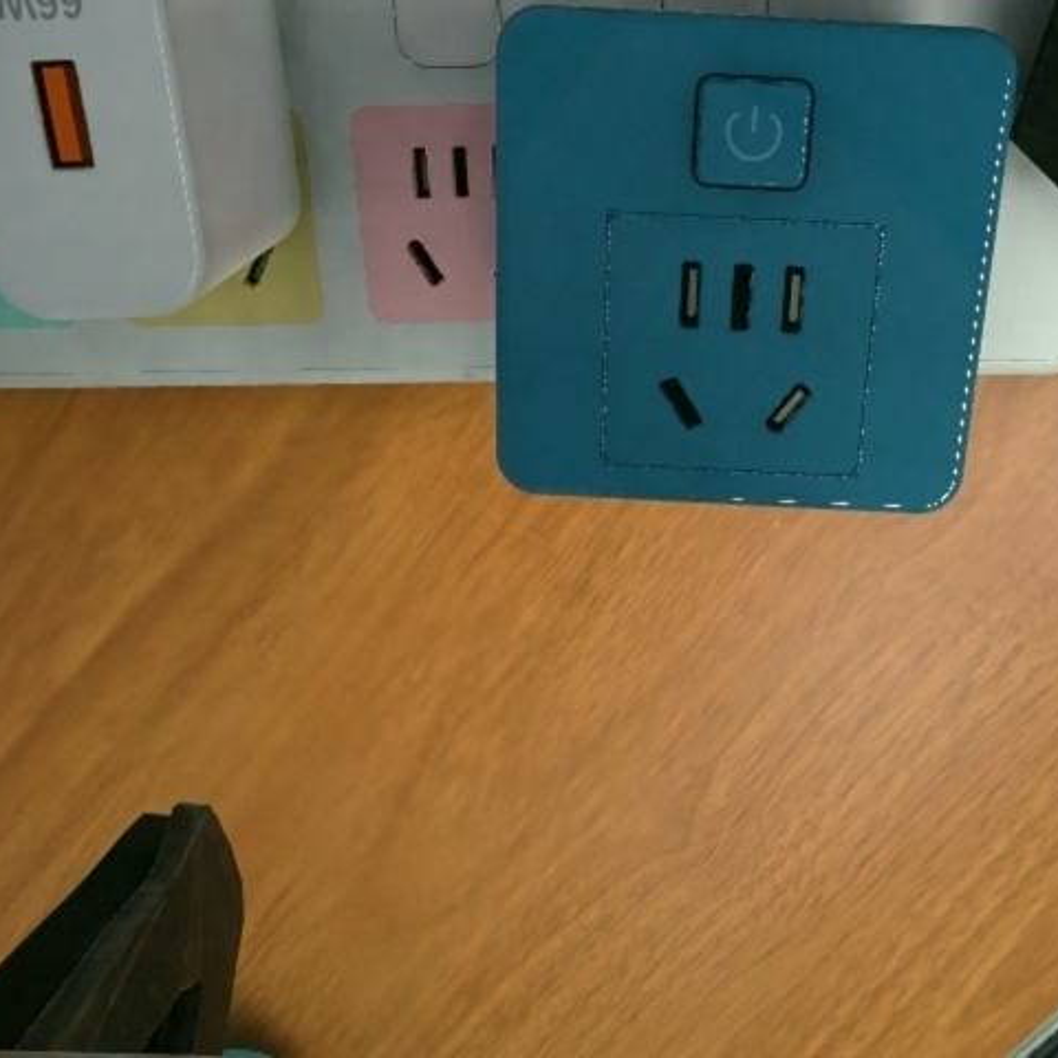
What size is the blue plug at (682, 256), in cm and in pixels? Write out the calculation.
Actual span ~ 6.0 cm
Endpoints: (496, 246), (989, 273)
Span in the image = sqrt((989 - 496)**2 + (273 - 246)**2) = 494 px
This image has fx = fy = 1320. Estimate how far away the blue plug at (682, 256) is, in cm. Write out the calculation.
Distance from the camera = focal length * actual span / span in the image = 1320 * 6.0 / 494 = 16.0 cm
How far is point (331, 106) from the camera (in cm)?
21.0
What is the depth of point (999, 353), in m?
0.23
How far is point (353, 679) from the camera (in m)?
0.28
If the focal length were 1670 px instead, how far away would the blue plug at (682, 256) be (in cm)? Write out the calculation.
Distance from the camera = focal length * actual span / span in the image = 1670 * 6.0 / 494 = 20.3 cm
